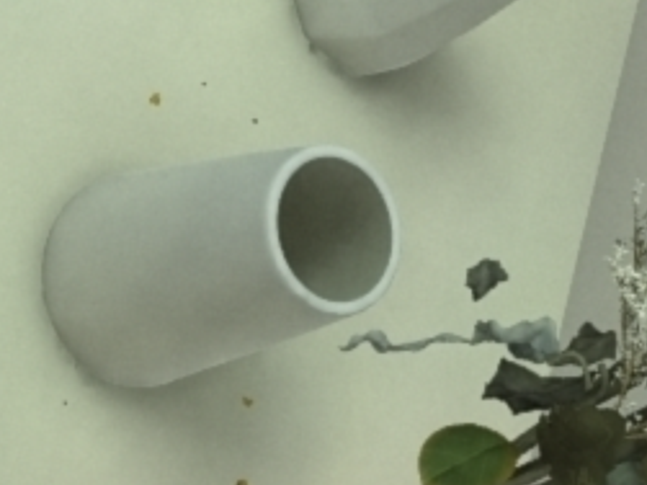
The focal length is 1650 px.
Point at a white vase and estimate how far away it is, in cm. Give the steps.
Location: (333, 241)
Opposite edges: (189, 162), (253, 352)
Apparent size = √((253 − 189)² + (352 − 162)²) = 200 px
Real size ≈ 6.9 cm
Depth = focal length × real size / apparent size = 1650 × 6.9 / 200 = 56.9 cm
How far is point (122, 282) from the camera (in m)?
0.570
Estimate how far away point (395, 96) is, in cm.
74.0
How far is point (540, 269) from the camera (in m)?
0.769
